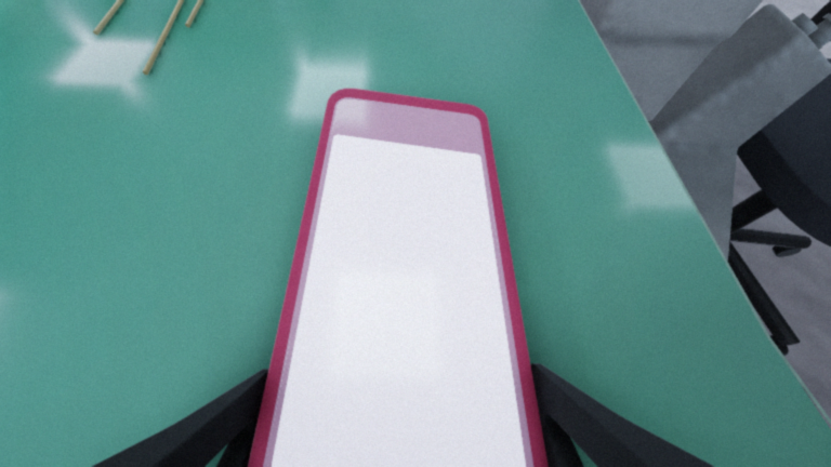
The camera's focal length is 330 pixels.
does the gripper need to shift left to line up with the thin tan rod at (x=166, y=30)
Yes
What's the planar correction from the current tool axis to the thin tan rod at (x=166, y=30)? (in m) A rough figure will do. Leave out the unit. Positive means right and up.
-0.16, 0.14
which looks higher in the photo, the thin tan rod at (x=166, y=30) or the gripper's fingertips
The thin tan rod at (x=166, y=30)
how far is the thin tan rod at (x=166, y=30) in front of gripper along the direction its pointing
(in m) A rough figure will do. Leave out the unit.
0.16
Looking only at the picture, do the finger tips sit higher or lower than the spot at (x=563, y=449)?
Higher
